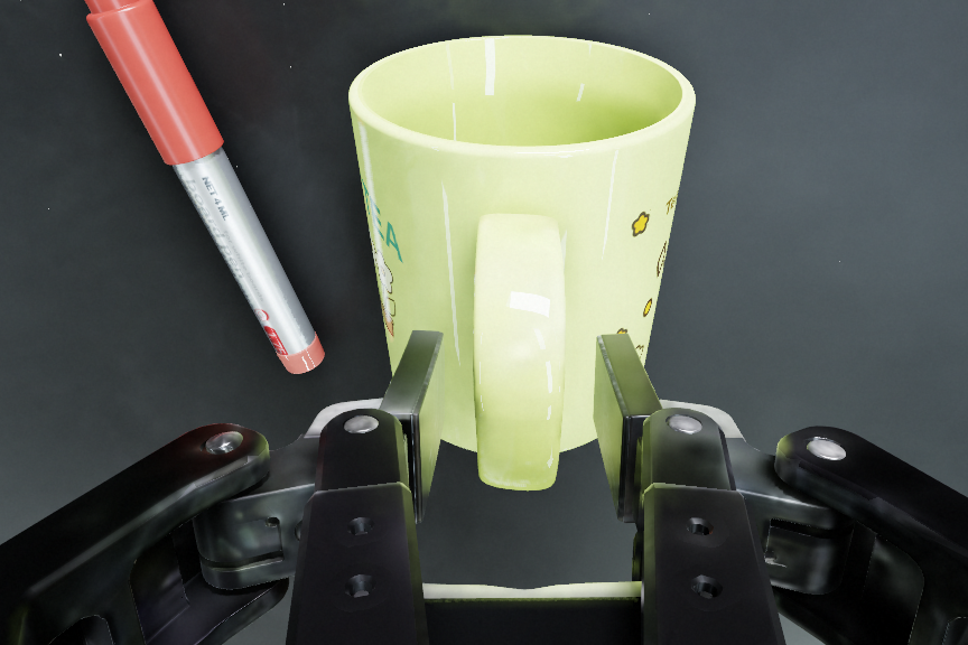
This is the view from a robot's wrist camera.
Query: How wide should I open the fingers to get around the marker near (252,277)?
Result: 0.6 inches
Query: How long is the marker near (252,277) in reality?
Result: 3.5 inches
